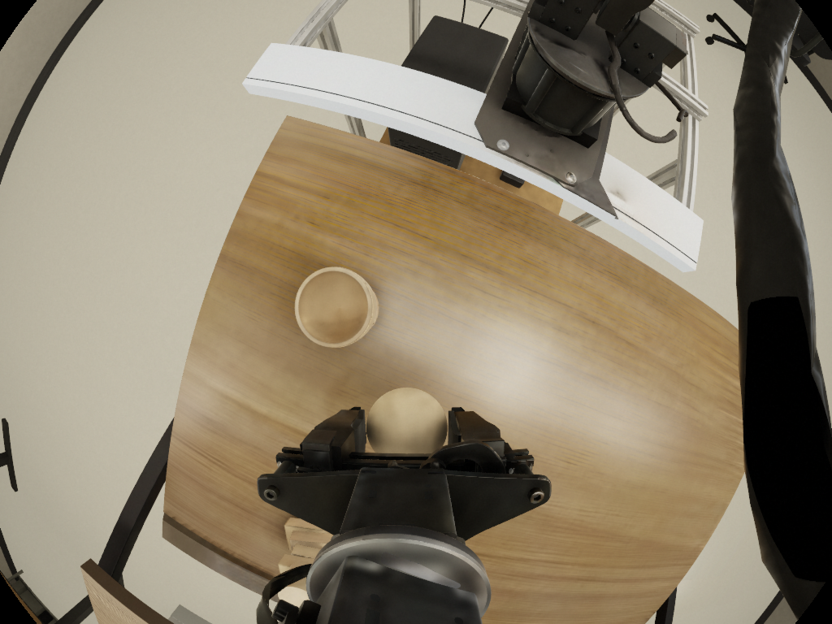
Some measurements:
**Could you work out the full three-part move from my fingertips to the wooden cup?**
Left: 4.8 cm, then up: 5.4 cm, then forward: 4.3 cm.

